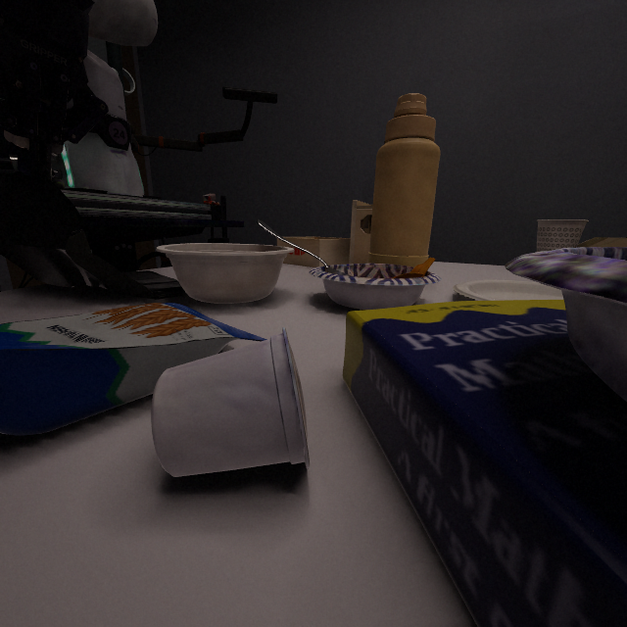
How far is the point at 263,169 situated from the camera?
82.75 inches

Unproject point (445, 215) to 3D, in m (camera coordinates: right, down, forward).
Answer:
(0.750, -0.561, 1.763)

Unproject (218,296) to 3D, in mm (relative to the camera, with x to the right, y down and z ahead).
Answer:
(-101, -18, 332)

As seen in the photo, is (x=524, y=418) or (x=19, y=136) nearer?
(x=524, y=418)

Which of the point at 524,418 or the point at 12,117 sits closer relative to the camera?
the point at 524,418

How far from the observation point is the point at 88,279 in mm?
380

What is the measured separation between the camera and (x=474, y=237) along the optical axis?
5.697ft

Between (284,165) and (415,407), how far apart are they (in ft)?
7.215

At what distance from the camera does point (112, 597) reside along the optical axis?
0.243ft

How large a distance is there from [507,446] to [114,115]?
2.517 ft

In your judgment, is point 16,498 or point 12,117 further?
point 12,117

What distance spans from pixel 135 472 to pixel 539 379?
13.7 centimetres

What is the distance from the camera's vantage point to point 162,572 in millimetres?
79

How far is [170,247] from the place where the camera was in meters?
0.369

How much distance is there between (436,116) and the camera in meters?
1.662

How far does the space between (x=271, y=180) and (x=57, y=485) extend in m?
2.220

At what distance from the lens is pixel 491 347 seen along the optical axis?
0.116 meters
